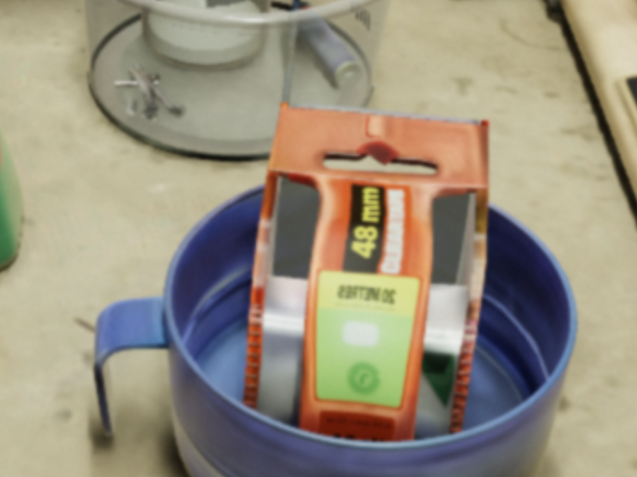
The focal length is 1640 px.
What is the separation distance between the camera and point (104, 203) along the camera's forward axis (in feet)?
1.729

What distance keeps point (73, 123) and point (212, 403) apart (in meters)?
0.187

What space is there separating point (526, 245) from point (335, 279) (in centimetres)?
7.0

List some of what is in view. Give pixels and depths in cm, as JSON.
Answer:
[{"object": "blue round container", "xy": [522, 360], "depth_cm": 46.7}]

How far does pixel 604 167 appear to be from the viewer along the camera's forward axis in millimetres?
557

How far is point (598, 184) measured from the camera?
54.9cm

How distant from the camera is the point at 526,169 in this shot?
1.816 ft

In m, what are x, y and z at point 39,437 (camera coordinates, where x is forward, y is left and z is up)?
(0.447, 0.077, -0.055)

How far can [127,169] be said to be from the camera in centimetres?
54.1

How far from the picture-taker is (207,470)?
420mm

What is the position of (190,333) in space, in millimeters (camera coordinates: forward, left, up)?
(454, 35, -26)

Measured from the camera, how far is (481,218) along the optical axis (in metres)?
0.432

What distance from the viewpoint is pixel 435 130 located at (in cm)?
44.8
